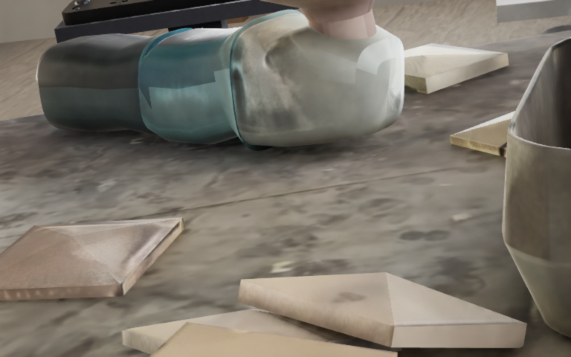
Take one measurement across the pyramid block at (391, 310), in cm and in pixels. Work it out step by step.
Actual size: about 8.3 cm
Edge pixels: (278, 277), (517, 348)
Size in the image = sqrt((517 - 278)^2 + (348 - 277)^2) = 249 px
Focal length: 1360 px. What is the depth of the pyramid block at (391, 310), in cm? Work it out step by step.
Depth = focal length * actual size / size in the image = 1360 * 8.3 / 249 = 45.3 cm
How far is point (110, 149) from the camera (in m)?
0.764
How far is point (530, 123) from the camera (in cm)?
49.4
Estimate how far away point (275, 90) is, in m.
0.669
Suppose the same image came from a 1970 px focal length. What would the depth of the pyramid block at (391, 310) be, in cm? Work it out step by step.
Depth = focal length * actual size / size in the image = 1970 * 8.3 / 249 = 65.7 cm
